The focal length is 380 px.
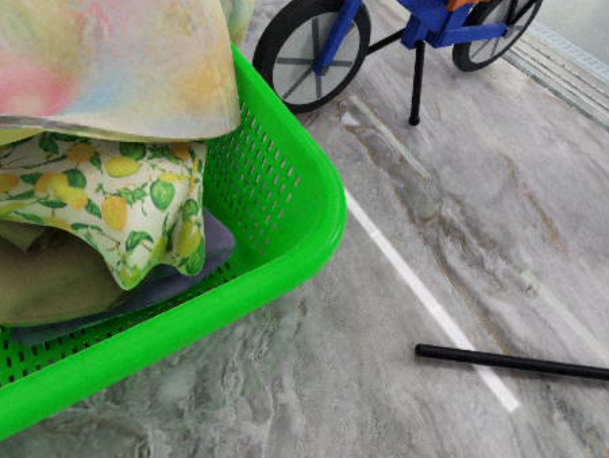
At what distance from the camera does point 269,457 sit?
0.215 metres

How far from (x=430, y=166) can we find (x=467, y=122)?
0.099m

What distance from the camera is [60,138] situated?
20.4cm

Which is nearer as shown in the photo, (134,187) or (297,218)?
(134,187)

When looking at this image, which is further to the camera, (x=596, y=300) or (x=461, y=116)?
(x=461, y=116)

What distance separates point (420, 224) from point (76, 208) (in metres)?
0.258

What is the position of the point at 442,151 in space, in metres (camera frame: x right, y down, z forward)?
(0.138, -0.080, 0.387)

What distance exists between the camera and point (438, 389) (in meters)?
0.254

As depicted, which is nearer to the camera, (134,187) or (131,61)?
(134,187)

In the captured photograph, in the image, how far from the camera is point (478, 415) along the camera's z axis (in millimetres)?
250

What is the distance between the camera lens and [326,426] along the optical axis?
9.01 inches

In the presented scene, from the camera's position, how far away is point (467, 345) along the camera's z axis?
0.275 meters

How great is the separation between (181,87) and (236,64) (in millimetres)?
44

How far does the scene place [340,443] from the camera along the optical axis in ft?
0.741

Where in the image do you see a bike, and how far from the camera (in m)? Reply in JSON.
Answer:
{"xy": [290, 64], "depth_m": 0.315}

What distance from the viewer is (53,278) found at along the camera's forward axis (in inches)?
7.55

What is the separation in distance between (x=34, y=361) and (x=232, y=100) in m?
0.188

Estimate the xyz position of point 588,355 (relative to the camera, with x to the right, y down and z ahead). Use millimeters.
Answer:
(199, 88, 289)
